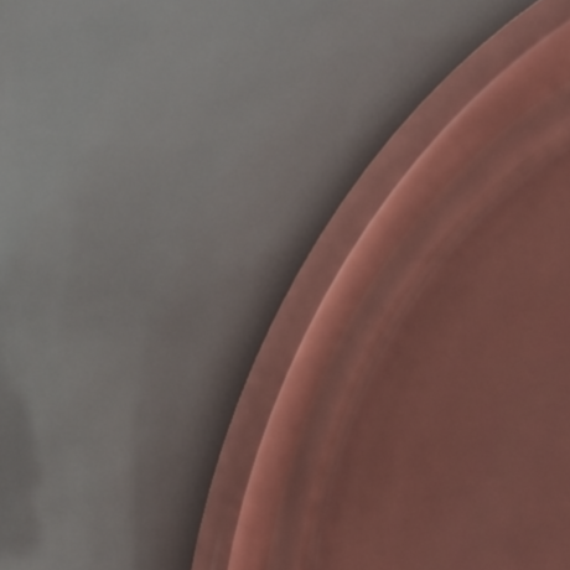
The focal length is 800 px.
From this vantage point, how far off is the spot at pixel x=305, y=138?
4 inches
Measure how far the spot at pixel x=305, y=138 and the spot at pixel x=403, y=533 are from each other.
2 inches
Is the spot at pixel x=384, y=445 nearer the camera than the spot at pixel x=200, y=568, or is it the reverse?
the spot at pixel x=200, y=568
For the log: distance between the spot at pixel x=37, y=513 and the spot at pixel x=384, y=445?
2 inches
